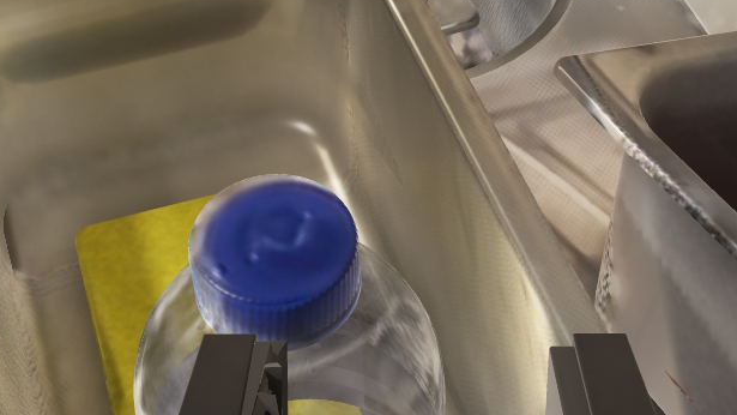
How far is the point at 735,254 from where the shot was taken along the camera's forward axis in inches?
15.61

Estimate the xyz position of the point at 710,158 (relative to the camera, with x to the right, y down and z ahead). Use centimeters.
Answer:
(12.3, -1.8, 50.0)

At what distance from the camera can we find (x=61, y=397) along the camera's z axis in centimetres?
46.8

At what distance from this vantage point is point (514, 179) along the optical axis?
39.9cm

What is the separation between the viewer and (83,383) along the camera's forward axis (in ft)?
1.549

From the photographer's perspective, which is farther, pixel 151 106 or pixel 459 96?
pixel 151 106

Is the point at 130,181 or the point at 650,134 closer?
the point at 650,134

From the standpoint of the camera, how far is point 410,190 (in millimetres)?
461

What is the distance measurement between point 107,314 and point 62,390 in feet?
0.103

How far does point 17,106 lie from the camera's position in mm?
502

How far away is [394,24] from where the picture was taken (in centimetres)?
44.3

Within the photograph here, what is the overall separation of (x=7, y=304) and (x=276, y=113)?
0.428 ft

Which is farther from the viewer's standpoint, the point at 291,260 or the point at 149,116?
the point at 149,116

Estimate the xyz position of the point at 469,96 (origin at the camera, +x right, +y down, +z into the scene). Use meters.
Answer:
(0.030, -0.033, 0.419)

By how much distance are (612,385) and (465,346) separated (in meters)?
0.283

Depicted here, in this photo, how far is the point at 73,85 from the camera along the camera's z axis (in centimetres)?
50.6

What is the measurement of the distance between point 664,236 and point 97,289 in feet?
0.615

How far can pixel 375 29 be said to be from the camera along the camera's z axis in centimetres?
46.2

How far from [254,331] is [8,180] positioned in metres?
0.295

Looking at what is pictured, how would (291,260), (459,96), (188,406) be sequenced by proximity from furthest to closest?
(459,96)
(291,260)
(188,406)

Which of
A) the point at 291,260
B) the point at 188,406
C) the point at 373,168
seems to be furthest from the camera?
the point at 373,168

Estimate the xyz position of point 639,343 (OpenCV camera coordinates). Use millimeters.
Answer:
(91, 46, 469)

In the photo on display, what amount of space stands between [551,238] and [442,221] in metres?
0.058
